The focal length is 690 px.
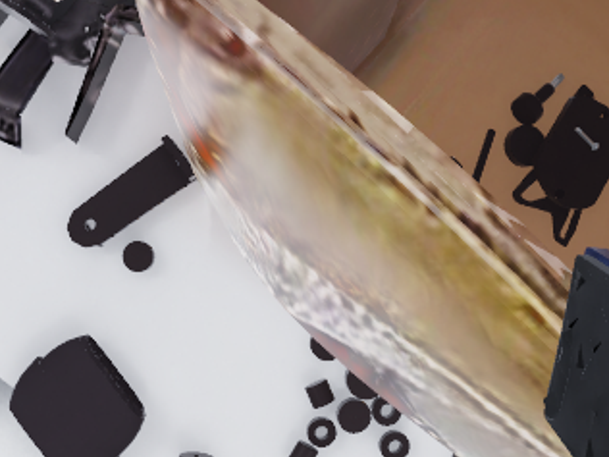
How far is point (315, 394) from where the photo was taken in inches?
16.47

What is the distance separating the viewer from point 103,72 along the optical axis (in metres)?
0.426

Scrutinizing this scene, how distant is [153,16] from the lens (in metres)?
0.156

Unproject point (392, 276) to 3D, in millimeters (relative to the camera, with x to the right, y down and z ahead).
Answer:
(22, 12, 174)

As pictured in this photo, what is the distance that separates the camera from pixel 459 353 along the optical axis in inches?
7.14

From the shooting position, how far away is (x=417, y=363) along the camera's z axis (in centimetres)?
22.0

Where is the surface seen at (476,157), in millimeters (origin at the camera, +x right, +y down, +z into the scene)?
(115, -48, 447)

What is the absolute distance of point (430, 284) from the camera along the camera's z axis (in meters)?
0.158

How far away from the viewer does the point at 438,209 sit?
0.463ft

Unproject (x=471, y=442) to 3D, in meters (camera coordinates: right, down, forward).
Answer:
(0.063, 0.078, 0.241)

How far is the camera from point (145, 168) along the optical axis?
0.424 meters

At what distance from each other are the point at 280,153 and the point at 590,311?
0.097 m

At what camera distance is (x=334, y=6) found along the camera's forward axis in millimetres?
285

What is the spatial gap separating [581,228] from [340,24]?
237mm
